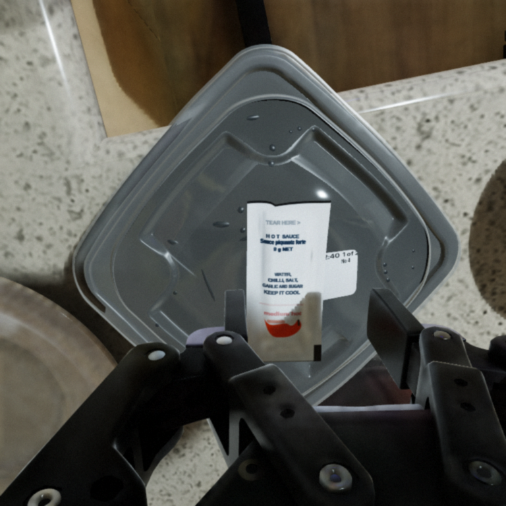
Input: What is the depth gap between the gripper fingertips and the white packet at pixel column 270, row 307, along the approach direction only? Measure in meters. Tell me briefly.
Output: Approx. 0.035 m.
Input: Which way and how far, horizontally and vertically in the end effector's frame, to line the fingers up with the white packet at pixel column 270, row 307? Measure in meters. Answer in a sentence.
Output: The gripper should go 0.010 m left and 0.015 m down.
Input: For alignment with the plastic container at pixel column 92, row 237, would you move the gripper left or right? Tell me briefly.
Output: Looks like left.
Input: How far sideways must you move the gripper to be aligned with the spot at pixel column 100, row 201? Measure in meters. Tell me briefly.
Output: Something like 0.109 m left.
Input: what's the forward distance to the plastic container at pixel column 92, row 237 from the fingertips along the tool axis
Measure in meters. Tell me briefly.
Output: Roughly 0.048 m ahead of the tips.
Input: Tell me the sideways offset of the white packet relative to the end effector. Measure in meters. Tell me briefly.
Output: Just about 0.010 m left.
